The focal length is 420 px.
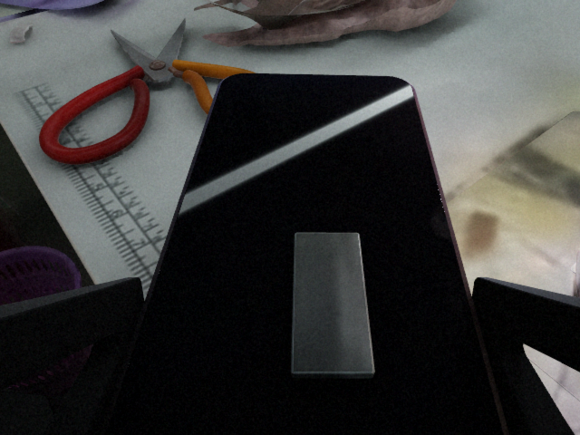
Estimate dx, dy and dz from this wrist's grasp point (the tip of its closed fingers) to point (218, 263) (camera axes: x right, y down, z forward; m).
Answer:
(-0.022, -0.009, 0.004)

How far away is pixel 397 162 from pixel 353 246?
4.0 centimetres

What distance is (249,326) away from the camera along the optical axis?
93mm

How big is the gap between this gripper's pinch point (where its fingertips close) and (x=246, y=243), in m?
0.022

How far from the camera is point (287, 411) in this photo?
0.081 m

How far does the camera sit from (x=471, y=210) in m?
0.214

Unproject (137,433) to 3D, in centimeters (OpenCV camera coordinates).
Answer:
(-2.8, 4.0, 7.9)

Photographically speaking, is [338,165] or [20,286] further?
[20,286]

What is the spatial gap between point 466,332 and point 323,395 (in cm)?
3.5

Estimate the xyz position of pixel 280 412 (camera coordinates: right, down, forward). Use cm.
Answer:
(-0.2, 3.8, 8.1)

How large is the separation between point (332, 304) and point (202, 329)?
0.029 m

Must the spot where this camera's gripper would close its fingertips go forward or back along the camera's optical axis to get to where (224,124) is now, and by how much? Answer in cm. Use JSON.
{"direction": "forward", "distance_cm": 4.5}

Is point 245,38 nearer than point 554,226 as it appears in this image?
No

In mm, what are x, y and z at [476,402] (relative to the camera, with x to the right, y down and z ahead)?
(37, 36, 81)

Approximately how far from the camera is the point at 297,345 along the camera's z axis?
87 millimetres

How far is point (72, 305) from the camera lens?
7.2cm

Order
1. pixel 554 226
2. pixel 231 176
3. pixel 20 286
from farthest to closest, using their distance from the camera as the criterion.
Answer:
pixel 20 286, pixel 554 226, pixel 231 176

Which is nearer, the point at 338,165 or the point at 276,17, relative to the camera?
the point at 338,165

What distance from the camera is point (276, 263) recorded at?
0.105 m

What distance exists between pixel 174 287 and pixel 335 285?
3.8cm

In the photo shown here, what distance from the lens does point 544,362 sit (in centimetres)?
16.0

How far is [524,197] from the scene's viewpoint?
0.220 metres

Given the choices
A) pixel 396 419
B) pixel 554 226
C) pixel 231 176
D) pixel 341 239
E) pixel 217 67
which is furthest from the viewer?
pixel 217 67

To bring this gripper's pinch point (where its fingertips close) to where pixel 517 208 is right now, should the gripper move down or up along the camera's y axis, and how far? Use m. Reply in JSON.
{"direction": "up", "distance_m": 0.025}

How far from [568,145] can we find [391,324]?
0.733ft

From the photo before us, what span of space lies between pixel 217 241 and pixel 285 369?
0.128ft

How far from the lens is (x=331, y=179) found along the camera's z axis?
0.126m
